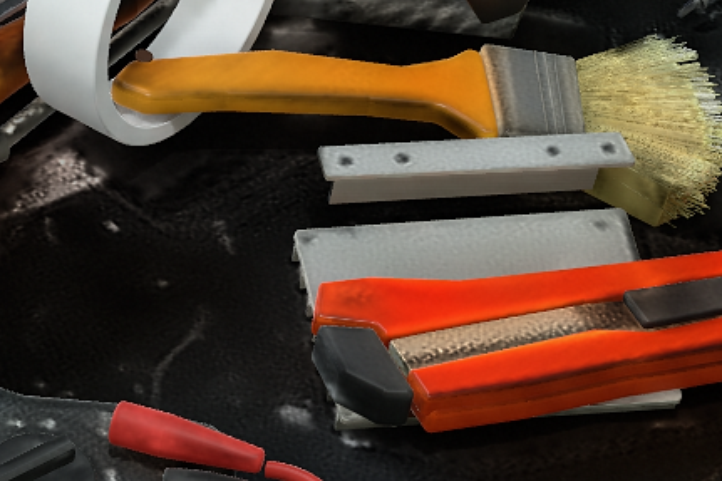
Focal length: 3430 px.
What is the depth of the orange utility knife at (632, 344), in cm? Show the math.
Real size ≈ 3.7 cm
Endpoints: (626, 263), (636, 395)
Size in pixels = √((636 - 626)² + (395 - 263)²) = 132 px
Depth = focal length × real size / size in pixels = 3430 × 3.7 / 132 = 96.1 cm
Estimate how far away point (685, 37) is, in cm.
101.9
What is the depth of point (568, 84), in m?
0.967
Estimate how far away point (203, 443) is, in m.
0.837
